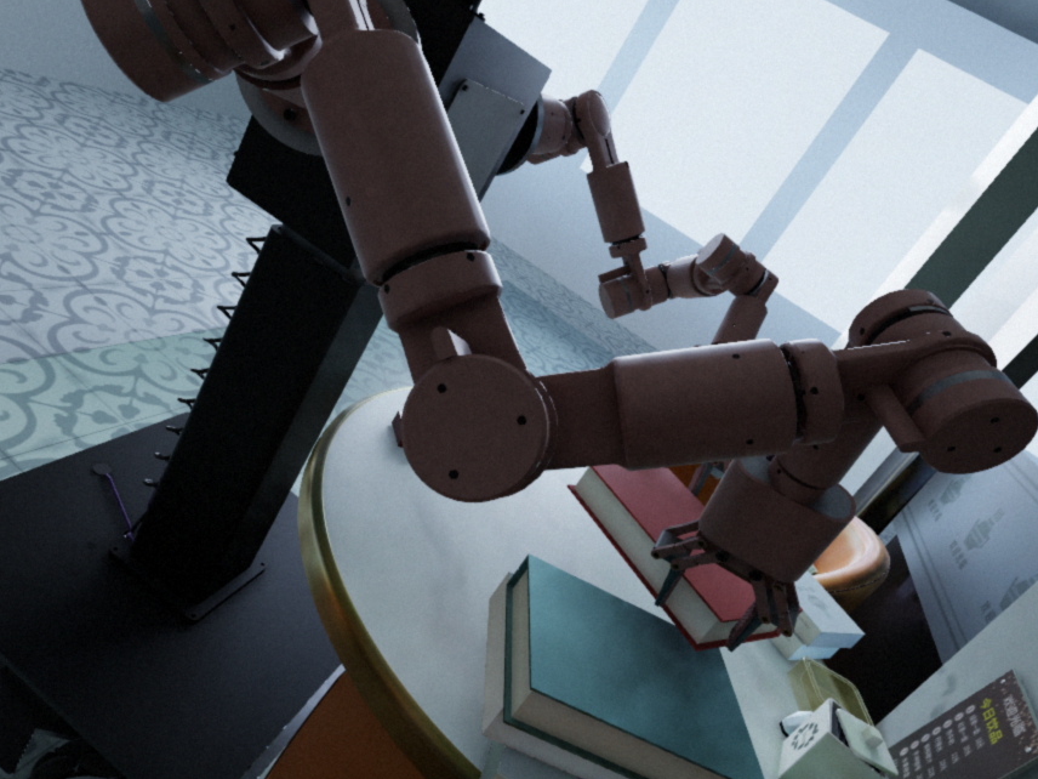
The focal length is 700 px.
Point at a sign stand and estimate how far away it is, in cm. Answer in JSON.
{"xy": [948, 761], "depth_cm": 72.8}
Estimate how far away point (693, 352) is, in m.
0.404
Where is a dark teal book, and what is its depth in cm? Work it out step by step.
Position in the image: (568, 633)
Edge pixels: (505, 632), (756, 755)
Size in pixels = sqrt((756 - 505)**2 + (755 - 632)**2) = 280 px
True size ~ 22.6 cm
Depth = focal length * true size / size in pixels = 700 * 22.6 / 280 = 56.5 cm
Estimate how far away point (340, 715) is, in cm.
71.3
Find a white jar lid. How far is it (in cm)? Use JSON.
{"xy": [862, 739], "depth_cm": 74.1}
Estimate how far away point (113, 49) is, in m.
0.396
